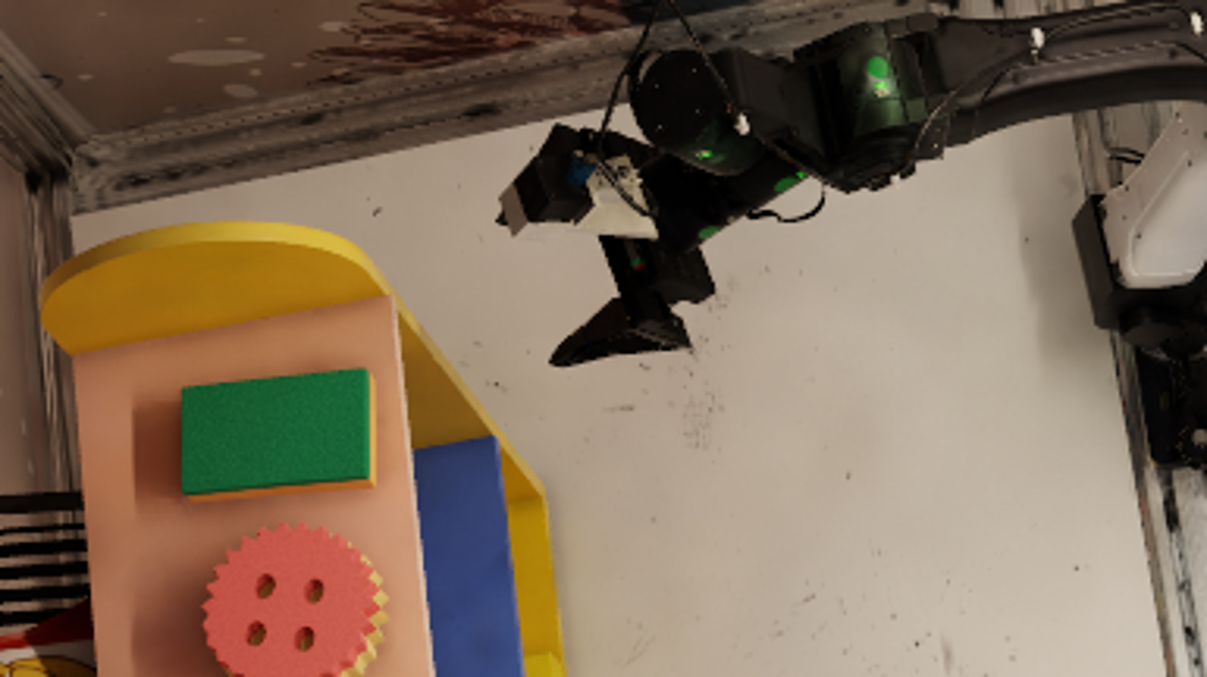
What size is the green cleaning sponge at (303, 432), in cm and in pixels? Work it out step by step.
True span ≈ 11.6 cm
Edges: (182, 442), (376, 427)
Span in pixels = √((376 − 182)² + (442 − 427)²) = 195 px
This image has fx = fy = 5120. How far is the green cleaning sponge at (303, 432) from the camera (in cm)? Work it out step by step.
Depth = focal length × true span / span in pixels = 5120 × 11.6 / 195 = 304.6 cm
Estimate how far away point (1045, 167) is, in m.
3.452
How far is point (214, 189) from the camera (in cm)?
354.0
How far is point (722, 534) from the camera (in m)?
3.411
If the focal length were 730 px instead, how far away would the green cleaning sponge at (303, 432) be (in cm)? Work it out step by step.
Depth = focal length × true span / span in pixels = 730 × 11.6 / 195 = 43.4 cm
